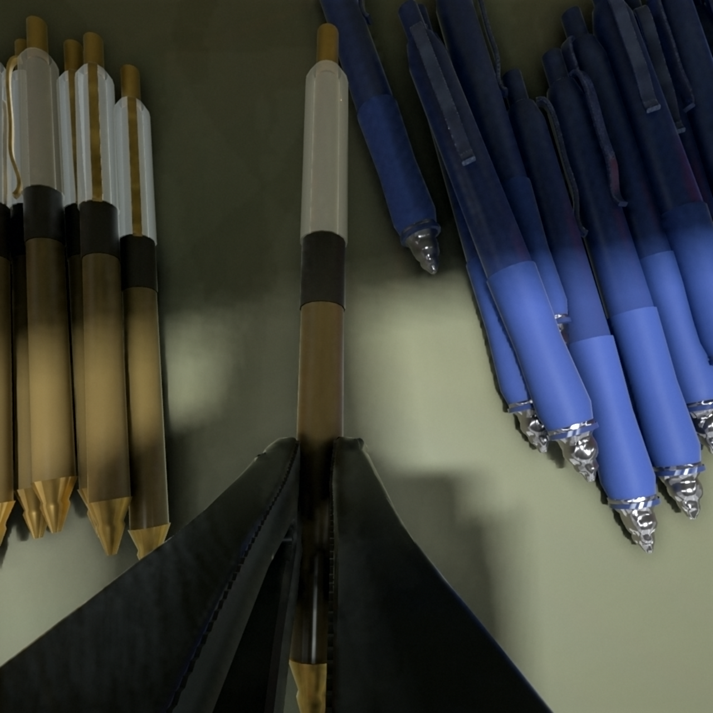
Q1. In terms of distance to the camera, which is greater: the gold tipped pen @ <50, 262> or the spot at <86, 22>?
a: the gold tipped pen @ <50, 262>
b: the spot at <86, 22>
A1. b

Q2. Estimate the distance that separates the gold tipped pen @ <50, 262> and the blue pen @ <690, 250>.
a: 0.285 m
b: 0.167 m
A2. b

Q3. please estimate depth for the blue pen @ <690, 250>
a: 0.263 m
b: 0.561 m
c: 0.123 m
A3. c

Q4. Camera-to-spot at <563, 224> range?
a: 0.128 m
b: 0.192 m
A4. a

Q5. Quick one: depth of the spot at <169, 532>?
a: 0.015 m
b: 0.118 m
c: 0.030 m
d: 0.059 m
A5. b

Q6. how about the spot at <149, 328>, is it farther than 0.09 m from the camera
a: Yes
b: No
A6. a

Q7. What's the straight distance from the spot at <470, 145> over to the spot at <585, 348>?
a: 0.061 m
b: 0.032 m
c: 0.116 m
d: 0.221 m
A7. a

